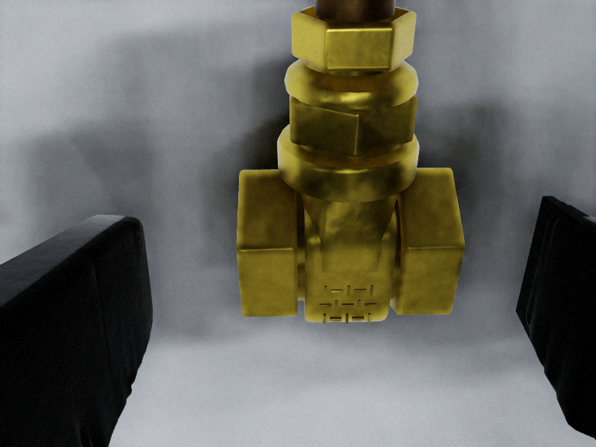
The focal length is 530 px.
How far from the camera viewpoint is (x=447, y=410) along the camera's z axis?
0.366 feet

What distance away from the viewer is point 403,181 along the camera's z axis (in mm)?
72

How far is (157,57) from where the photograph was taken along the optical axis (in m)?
0.09

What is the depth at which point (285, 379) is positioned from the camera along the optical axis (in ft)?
0.36

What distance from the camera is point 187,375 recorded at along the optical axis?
0.11 metres

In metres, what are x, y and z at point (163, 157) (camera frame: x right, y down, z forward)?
(-0.024, -0.012, 0.094)

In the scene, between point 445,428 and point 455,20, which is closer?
point 455,20

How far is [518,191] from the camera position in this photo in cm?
9.6

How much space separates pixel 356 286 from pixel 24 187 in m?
0.06

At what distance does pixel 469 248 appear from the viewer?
10.0cm

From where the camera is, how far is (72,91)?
0.09m

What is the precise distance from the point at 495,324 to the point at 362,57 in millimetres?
66

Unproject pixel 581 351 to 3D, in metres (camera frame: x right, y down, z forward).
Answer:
(0.038, 0.017, 0.071)

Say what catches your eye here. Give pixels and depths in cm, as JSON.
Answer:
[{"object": "brass valve", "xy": [355, 190], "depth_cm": 6.9}]

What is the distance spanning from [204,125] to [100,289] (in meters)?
0.04

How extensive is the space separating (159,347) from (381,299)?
50mm

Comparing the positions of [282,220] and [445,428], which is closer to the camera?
[282,220]
